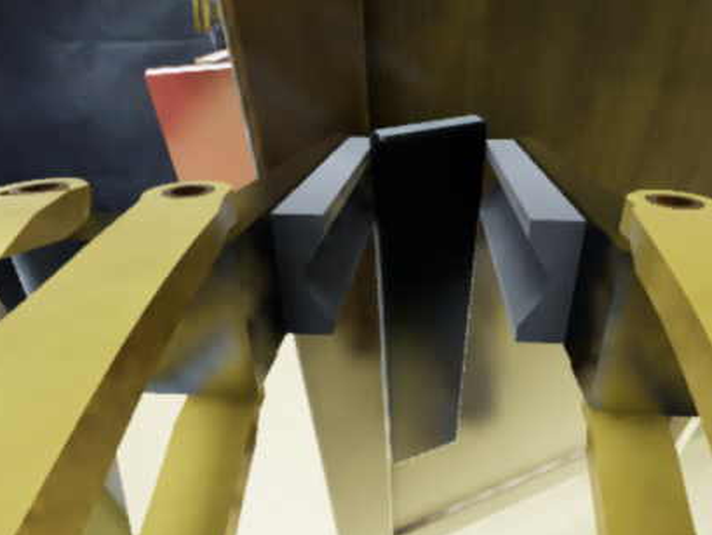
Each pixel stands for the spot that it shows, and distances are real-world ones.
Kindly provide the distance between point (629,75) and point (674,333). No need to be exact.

approx. 0.17 meters

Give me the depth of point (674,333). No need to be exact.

approx. 0.03 meters

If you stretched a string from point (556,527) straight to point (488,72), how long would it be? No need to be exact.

approx. 0.40 meters

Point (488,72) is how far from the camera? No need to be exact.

approx. 0.14 meters

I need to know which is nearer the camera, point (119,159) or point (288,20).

point (288,20)

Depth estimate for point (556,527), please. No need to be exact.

approx. 0.39 meters

